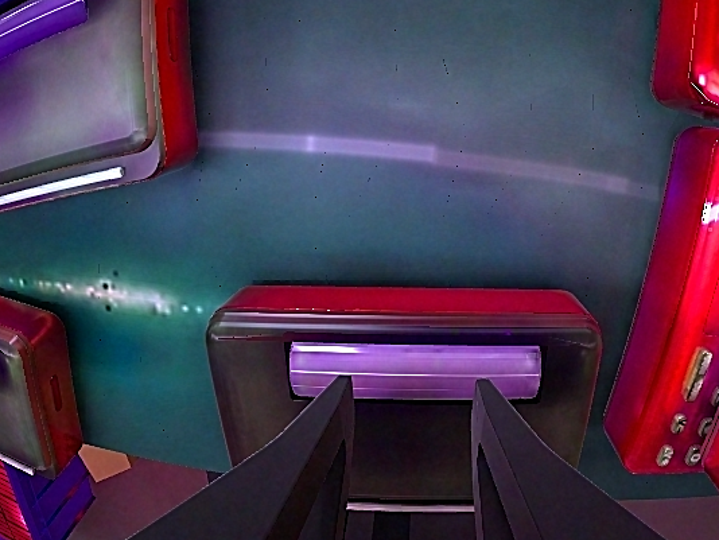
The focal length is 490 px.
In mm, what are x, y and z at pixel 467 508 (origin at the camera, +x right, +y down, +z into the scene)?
(33, 77, 141)

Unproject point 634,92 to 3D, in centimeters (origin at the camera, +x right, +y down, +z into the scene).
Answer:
(8.3, -5.6, 12.6)

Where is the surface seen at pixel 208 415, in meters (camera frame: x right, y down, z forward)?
(-0.061, 0.056, 0.179)

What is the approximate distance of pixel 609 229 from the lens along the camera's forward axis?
139 millimetres

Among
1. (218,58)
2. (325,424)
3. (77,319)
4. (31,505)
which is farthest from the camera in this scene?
(31,505)

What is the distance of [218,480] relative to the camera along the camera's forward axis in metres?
0.062

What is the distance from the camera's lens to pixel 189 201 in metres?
0.154

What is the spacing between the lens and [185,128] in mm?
135

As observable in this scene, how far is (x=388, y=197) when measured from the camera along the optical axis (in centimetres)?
14.6

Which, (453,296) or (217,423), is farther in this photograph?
(217,423)

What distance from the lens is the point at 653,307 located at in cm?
12.8

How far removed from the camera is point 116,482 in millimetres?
1220

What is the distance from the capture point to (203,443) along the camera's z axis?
184 mm

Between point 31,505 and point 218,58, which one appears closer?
point 218,58

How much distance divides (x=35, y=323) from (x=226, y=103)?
0.111 m

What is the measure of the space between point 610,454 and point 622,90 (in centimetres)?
13.6

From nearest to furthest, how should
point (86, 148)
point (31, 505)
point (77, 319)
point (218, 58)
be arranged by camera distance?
point (86, 148) < point (218, 58) < point (77, 319) < point (31, 505)

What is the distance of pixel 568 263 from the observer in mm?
144

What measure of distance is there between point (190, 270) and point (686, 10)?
0.566 ft

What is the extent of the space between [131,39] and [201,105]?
3.8 centimetres

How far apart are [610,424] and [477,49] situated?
0.429ft

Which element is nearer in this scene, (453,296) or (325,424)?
(325,424)

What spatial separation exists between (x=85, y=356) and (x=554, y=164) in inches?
7.53
